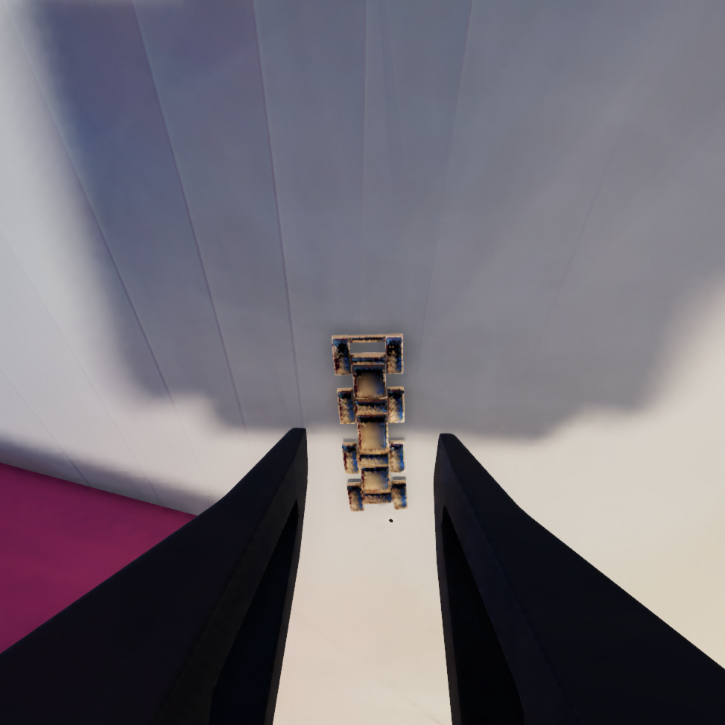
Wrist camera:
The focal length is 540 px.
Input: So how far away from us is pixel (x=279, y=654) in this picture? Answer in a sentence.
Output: In this image, the depth of pixel (x=279, y=654) is roughly 94 mm.
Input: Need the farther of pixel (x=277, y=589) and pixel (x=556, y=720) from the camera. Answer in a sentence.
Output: Comparing pixel (x=277, y=589) with pixel (x=556, y=720), the object at greater depth is pixel (x=277, y=589).
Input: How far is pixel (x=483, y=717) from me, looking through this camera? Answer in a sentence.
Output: Judging by eye, pixel (x=483, y=717) is 85 mm from the camera.
